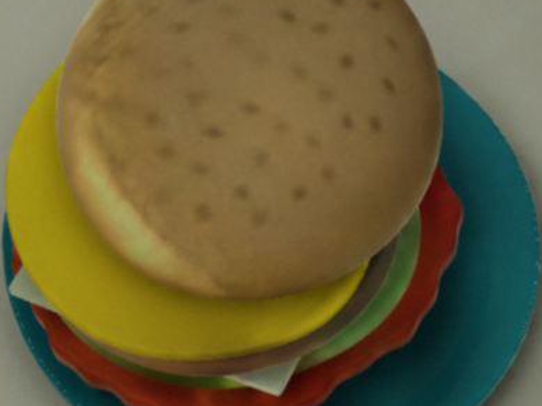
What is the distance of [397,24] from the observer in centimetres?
41.1

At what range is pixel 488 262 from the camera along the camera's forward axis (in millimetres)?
458

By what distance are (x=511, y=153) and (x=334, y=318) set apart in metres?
0.075

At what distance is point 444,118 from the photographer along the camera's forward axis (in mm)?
474

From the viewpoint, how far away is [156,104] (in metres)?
0.400

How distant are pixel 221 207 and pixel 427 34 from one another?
11.1cm

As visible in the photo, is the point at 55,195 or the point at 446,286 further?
the point at 446,286

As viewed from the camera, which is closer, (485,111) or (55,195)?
(55,195)

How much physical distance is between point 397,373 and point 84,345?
58 millimetres

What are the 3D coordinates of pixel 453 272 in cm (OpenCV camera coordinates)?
(3.4, 1.3, 46.0)

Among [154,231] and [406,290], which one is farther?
[406,290]

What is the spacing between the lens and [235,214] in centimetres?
39.5

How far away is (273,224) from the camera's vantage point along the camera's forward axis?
15.56 inches

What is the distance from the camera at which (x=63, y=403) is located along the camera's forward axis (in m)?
0.448

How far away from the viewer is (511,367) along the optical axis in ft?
1.490

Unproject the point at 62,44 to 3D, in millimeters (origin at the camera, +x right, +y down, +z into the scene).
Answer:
(-42, -32, 490)

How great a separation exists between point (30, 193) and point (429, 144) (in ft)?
0.224

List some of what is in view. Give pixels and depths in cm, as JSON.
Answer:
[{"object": "tomato slice", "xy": [177, 398], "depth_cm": 42.7}, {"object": "toy hamburger", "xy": [286, 123], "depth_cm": 39.7}, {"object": "cheese slice", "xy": [67, 265], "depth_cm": 41.1}]
